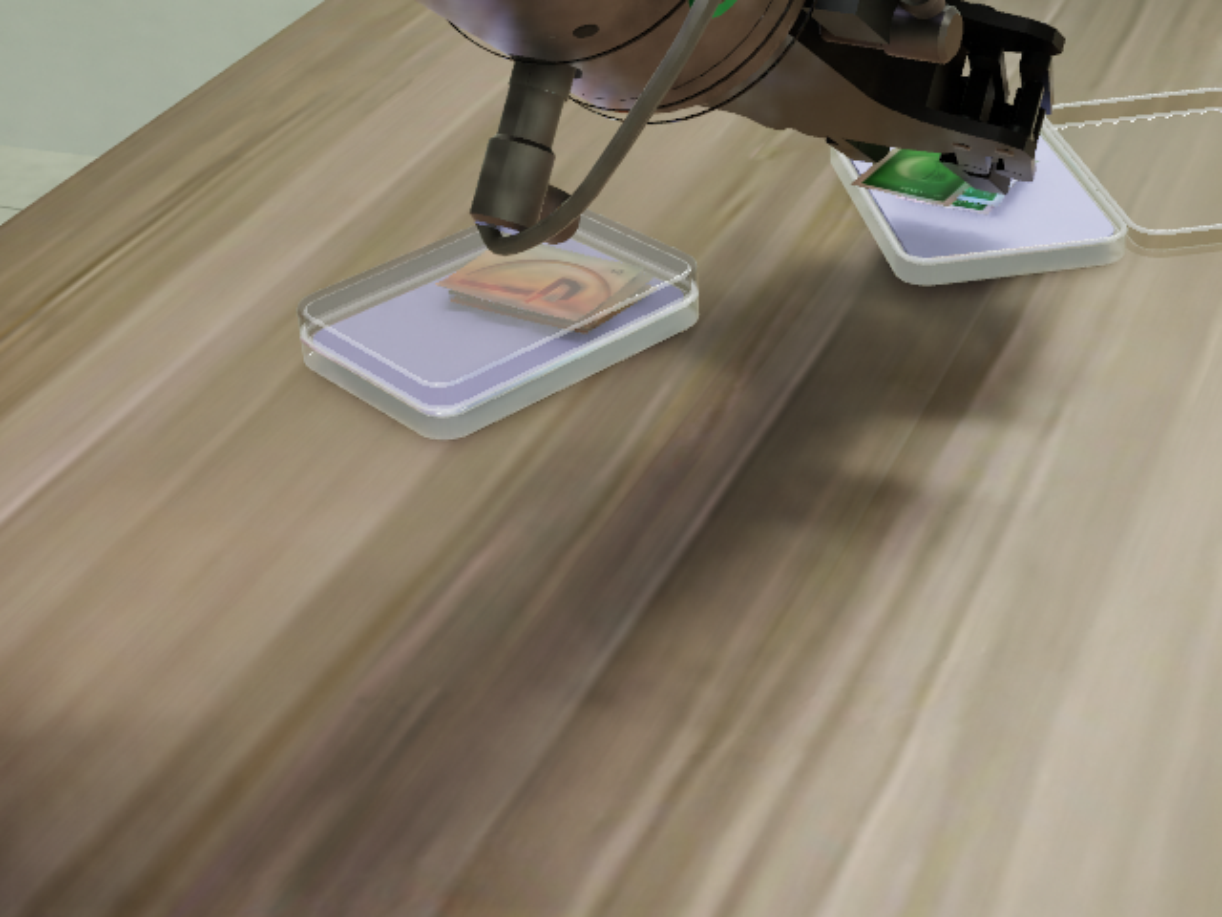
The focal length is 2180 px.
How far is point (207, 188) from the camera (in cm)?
59.7
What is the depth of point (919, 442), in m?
0.467
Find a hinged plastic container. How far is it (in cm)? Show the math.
Pixel: (436, 360)
Opposite edges: (338, 385), (670, 246)
Apparent size = √((670 − 338)² + (385 − 246)²) = 360 px
Physical size ≈ 8.6 cm
Distance from the camera = focal length × physical size / apparent size = 2180 × 8.6 / 360 = 52.1 cm
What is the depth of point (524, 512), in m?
0.451
